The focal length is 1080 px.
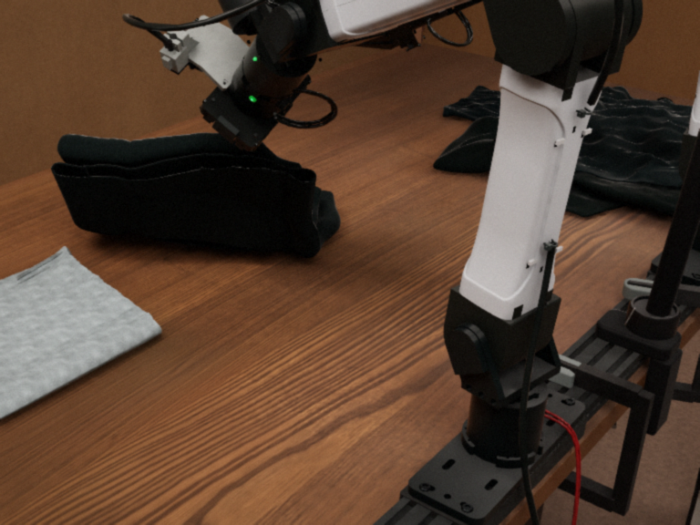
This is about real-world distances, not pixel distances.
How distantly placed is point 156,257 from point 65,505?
1.406 feet

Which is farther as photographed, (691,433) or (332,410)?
(691,433)

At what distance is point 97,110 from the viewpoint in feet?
4.875

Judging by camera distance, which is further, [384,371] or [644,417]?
[384,371]

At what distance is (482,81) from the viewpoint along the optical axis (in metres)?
1.884

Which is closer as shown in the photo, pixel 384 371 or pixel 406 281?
pixel 384 371

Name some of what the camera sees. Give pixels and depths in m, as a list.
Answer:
- folded light clothes (82, 310): 1.088 m
- folded black clothes (215, 174): 1.141 m

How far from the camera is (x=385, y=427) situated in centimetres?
98.2

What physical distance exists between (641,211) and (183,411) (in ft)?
2.389

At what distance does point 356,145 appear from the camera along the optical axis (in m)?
1.587

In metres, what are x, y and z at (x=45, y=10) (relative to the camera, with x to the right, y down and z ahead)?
(-0.383, -0.317, 1.361)

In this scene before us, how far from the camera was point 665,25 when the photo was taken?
1834 mm

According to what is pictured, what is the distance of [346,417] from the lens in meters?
0.992

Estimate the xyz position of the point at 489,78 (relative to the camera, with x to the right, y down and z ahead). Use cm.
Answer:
(24.5, -32.2, 190.0)

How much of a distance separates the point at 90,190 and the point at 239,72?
0.241 m

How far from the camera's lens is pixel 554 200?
0.799m

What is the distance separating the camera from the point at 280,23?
0.899 m

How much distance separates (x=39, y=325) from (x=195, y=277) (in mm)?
203
